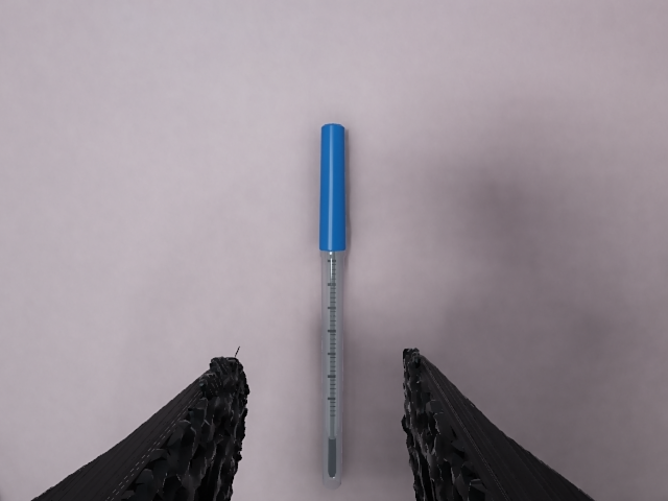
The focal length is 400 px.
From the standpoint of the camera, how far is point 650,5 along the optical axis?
5.08 inches

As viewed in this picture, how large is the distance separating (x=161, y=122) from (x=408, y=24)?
8.8 cm

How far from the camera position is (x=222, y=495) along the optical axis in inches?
3.17

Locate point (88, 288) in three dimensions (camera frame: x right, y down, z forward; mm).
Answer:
(-86, 13, 144)

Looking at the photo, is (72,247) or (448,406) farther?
(72,247)

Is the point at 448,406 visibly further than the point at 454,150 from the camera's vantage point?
No

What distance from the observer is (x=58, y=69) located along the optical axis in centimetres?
13.7

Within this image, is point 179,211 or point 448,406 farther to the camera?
point 179,211

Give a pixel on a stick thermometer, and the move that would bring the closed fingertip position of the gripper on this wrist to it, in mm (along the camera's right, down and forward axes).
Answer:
(333,220), offset (2, -39, 35)

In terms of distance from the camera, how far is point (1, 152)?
141 mm

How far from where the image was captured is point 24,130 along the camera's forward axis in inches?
5.50

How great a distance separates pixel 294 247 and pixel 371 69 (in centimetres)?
6.5

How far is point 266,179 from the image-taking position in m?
0.139

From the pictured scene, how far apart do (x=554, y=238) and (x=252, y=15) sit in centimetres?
12.6

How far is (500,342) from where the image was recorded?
14.3 cm

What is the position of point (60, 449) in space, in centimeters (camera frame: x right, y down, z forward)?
(-10.0, 7.3, 15.2)

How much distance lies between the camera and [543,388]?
144 mm

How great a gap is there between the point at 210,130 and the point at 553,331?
0.454 ft
